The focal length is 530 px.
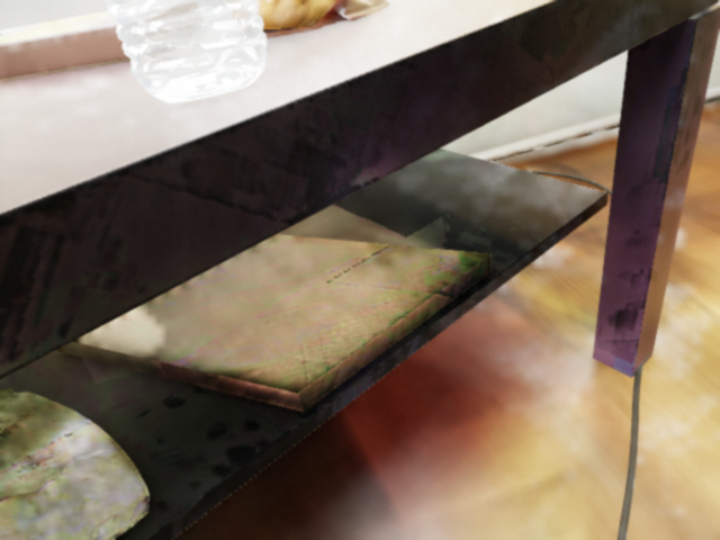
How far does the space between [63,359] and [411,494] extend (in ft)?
1.191

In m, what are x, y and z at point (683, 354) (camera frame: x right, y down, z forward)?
(0.396, 0.104, 0.644)

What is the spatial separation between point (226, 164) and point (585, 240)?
798mm

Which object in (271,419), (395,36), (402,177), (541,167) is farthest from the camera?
(541,167)

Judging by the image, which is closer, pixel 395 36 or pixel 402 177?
pixel 395 36

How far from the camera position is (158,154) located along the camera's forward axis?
180mm

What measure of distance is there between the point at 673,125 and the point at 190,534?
0.603 meters

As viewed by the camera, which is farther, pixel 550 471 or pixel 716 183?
pixel 716 183

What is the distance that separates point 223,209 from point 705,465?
557mm

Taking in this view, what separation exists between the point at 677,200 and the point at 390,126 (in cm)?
39.9

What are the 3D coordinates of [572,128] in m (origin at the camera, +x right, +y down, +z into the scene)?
(0.462, -0.308, 1.146)

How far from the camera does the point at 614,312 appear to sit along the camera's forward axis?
0.597m

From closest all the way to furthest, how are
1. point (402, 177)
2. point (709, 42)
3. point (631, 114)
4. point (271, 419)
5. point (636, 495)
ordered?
point (271, 419) → point (709, 42) → point (631, 114) → point (636, 495) → point (402, 177)

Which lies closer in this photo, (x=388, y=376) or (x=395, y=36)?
(x=395, y=36)

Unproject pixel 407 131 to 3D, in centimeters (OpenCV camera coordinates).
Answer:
(2.3, -6.7, 25.3)

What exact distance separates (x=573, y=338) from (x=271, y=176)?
59.1 centimetres

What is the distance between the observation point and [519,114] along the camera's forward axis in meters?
1.101

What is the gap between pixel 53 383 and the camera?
455 mm

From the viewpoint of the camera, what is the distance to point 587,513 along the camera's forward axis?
0.503 meters

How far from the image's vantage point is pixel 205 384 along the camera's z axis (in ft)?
1.368

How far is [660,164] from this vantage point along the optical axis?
1.559 ft

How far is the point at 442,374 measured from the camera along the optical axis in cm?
67.6

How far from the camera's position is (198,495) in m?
0.341
